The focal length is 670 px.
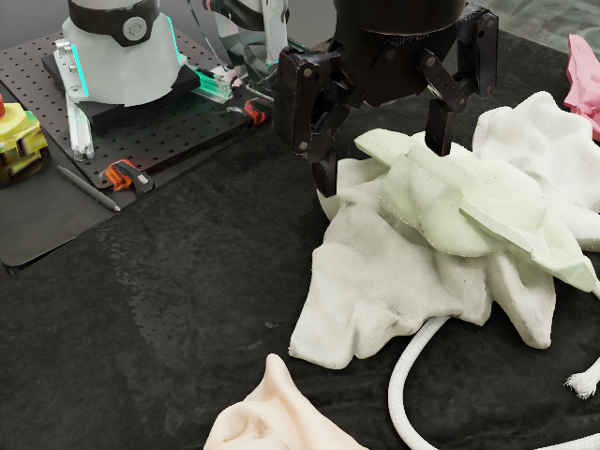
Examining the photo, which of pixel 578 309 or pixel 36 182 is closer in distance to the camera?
pixel 578 309

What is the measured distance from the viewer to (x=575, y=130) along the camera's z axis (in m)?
0.74

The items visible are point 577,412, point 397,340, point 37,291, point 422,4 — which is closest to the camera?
point 422,4

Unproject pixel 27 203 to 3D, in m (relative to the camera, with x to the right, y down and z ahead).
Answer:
(-0.361, -0.028, 0.883)

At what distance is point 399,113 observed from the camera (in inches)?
34.24

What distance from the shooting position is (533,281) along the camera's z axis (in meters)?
0.59

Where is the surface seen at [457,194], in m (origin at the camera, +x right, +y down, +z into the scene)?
(0.138, -0.027, 0.584)

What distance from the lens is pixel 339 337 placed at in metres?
0.60

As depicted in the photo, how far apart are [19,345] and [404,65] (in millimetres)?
441

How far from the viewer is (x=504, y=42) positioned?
99.6 cm

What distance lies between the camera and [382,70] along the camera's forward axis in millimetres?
387

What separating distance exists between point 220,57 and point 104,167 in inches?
13.30

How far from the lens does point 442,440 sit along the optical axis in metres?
0.54

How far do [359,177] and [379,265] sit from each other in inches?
4.89

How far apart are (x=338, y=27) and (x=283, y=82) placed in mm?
44

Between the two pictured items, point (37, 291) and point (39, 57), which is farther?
point (39, 57)

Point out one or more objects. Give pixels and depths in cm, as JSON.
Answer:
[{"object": "white rope", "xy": [412, 437], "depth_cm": 52.5}, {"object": "pen", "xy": [100, 197], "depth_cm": 87.0}]

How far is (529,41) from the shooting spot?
3.274 ft
